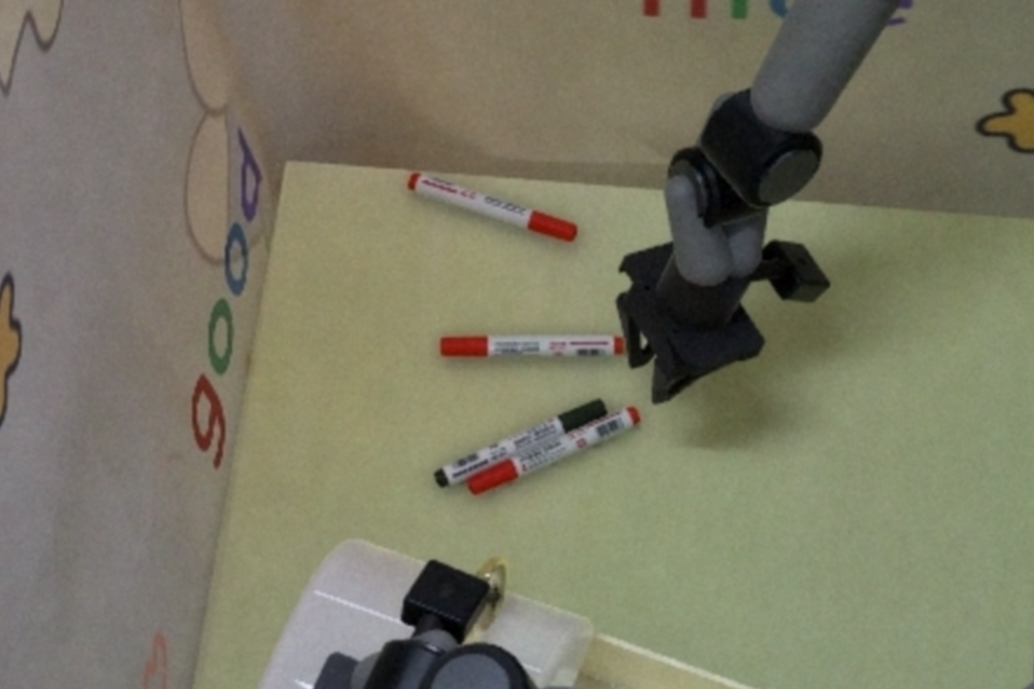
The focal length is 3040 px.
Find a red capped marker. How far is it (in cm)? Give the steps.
Location: (505, 345)
Edge pixels: (487, 345), (623, 345)
Size in the image = 623 − 487 = 136 px
True size ≈ 10.3 cm
Depth = focal length × true size / size in the image = 3040 × 10.3 / 136 = 230.2 cm
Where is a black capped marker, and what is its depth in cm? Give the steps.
Location: (495, 455)
Edge pixels: (436, 480), (562, 424)
Size in the image = √((562 − 436)² + (480 − 424)²) = 138 px
True size ≈ 10.4 cm
Depth = focal length × true size / size in the image = 3040 × 10.4 / 138 = 229.1 cm
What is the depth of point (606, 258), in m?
2.359
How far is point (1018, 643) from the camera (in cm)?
217.7
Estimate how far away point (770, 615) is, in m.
2.205
